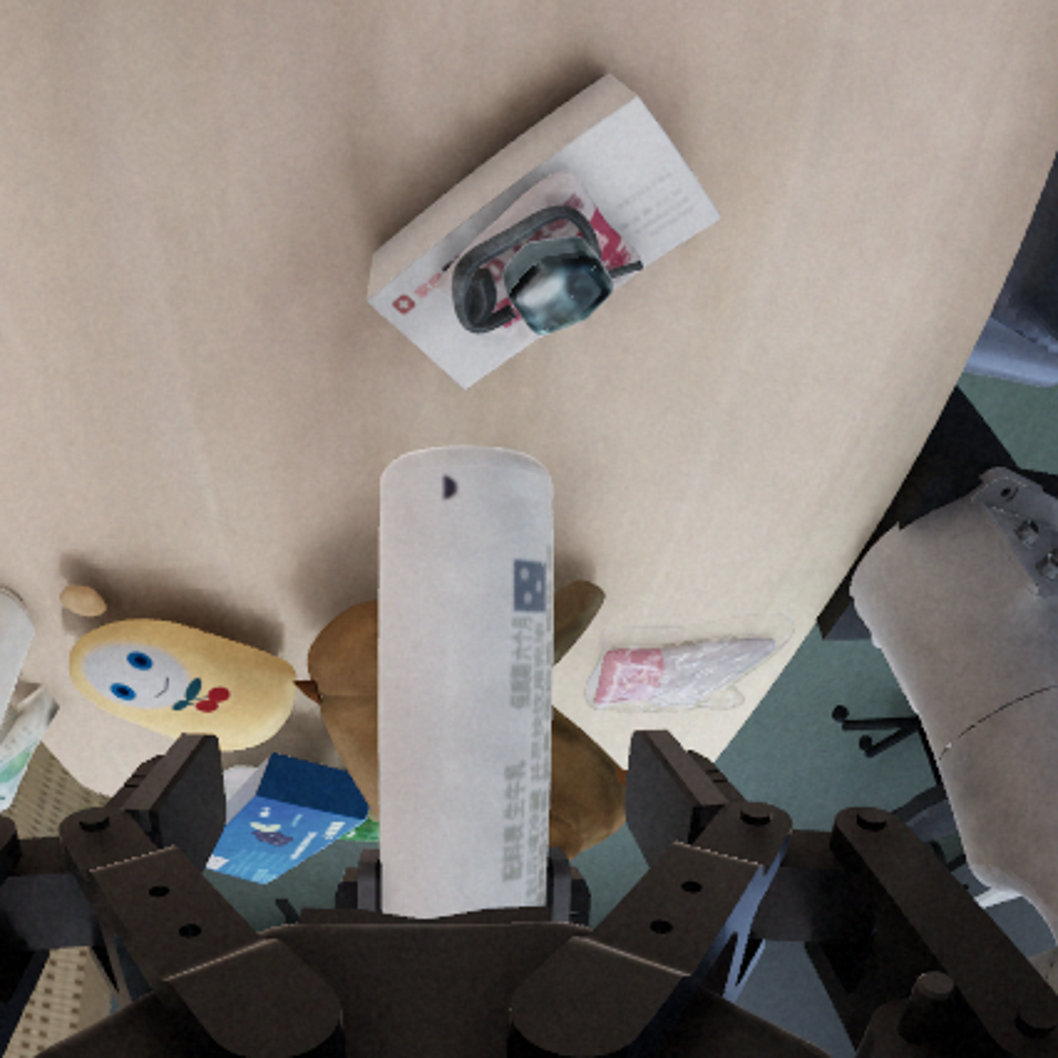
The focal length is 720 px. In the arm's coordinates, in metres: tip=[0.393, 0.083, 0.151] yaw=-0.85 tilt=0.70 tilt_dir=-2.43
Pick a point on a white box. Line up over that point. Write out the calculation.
White box: pixel (602, 130)
Going straight down, the gripper lands at: (423, 565)
Error right in the image ≈ 0.062 m
Error up in the image ≈ 0.078 m
Image right, in the arm's axes = (cos(yaw), sin(yaw)) = (cos(-0.85), sin(-0.85)) = (0.660, -0.751)
Image up, in the arm's axes = (-sin(yaw), cos(yaw)) = (0.751, 0.660)
Move = error right × image right + error up × image up = 0.062 × (0.660, -0.751) + 0.078 × (0.751, 0.660) = (0.099, 0.005) m
New position = tip + move = (0.393, 0.083) + (0.099, 0.005) = (0.492, 0.088) m
Distance to move = √(0.099² + 0.005²) = 0.099 m
Lined up already (within 0.02 m)? 0.099 ≥ 0.02, so no
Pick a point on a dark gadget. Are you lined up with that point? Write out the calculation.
Dark gadget: pixel (565, 276)
Going straight down, the gripper lands at: (423, 565)
Error right in the image ≈ 0.047 m
Error up in the image ≈ 0.034 m
Image right, in the arm's axes = (cos(yaw), sin(yaw)) = (cos(-0.85), sin(-0.85)) = (0.660, -0.751)
Image up, in the arm's axes = (-sin(yaw), cos(yaw)) = (0.751, 0.660)
Move = error right × image right + error up × image up = 0.047 × (0.660, -0.751) + 0.034 × (0.751, 0.660) = (0.057, -0.013) m
New position = tip + move = (0.393, 0.083) + (0.057, -0.013) = (0.450, 0.070) m
Distance to move = √(0.057² + (-0.013)²) = 0.058 m
Lined up (within 0.02 m)? 0.058 ≥ 0.02, so no
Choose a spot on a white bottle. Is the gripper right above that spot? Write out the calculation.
White bottle: pixel (463, 718)
Going straight down, the gripper lands at: (423, 565)
Error right in the image ≈ 0.010 m
Error up in the image ≈ -0.019 m
Image right, in the arm's axes = (cos(yaw), sin(yaw)) = (cos(-0.85), sin(-0.85)) = (0.660, -0.751)
Image up, in the arm's axes = (-sin(yaw), cos(yaw)) = (0.751, 0.660)
Move = error right × image right + error up × image up = 0.010 × (0.660, -0.751) + (-0.019) × (0.751, 0.660) = (-0.008, -0.020) m
New position = tip + move = (0.393, 0.083) + (-0.008, -0.020) = (0.385, 0.063) m
Distance to move = √((-0.008)² + (-0.020)²) = 0.022 m
Lined up (within 0.02 m)? 0.022 ≥ 0.02, so no
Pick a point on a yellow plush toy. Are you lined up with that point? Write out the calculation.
Yellow plush toy: pixel (204, 691)
Going straight down, the gripper lands at: (423, 565)
Error right in the image ≈ -0.143 m
Error up in the image ≈ -0.249 m
Image right, in the arm's axes = (cos(yaw), sin(yaw)) = (cos(-0.85), sin(-0.85)) = (0.660, -0.751)
Image up, in the arm's axes = (-sin(yaw), cos(yaw)) = (0.751, 0.660)
Move = error right × image right + error up × image up = -0.143 × (0.660, -0.751) + (-0.249) × (0.751, 0.660) = (-0.281, -0.057) m
New position = tip + move = (0.393, 0.083) + (-0.281, -0.057) = (0.112, 0.026) m
Distance to move = √((-0.281)² + (-0.057)²) = 0.287 m
Lined up (within 0.02 m)? 0.287 ≥ 0.02, so no
